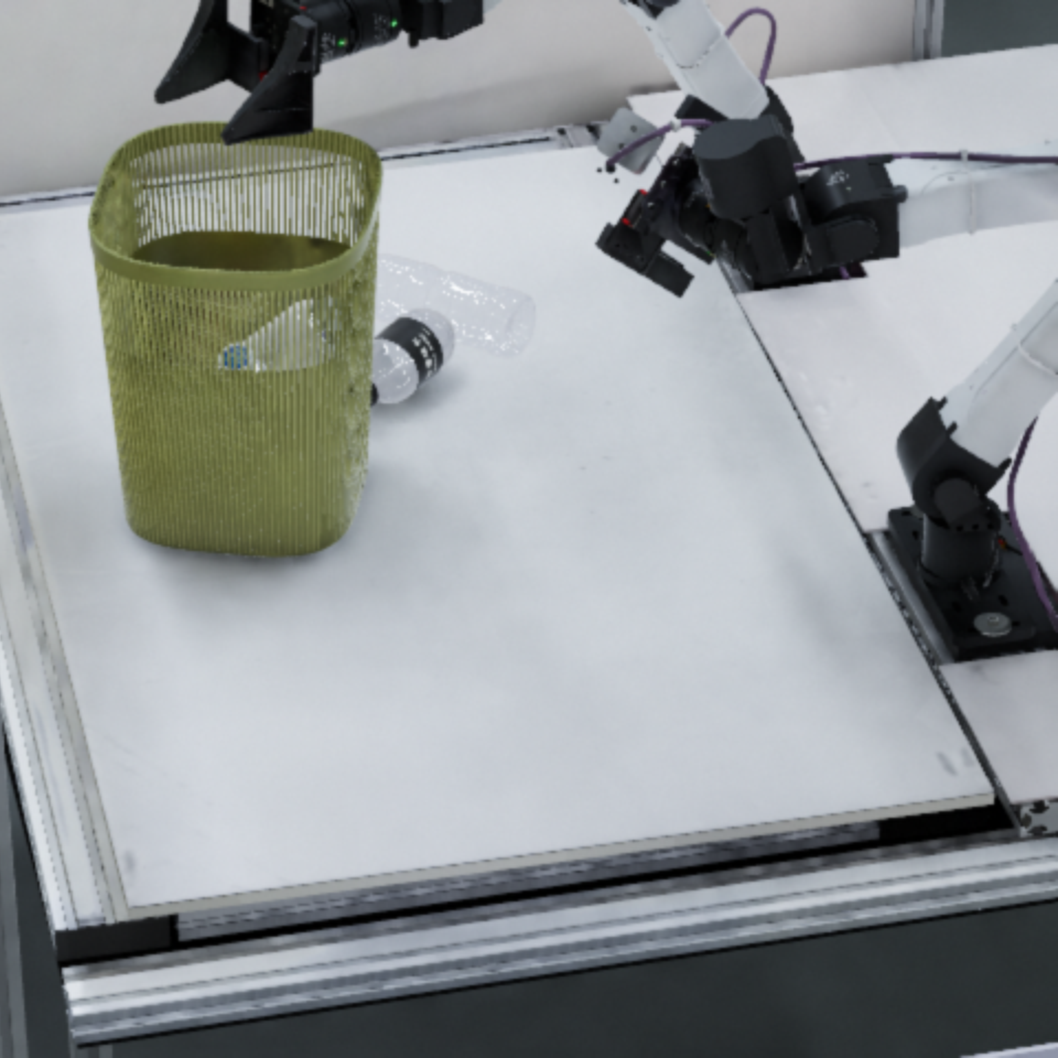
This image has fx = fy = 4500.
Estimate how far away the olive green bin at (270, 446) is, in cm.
396.6
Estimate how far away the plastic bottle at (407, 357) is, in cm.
404.3
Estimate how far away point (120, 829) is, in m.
3.575
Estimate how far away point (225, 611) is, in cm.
382.2
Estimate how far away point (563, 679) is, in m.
3.722
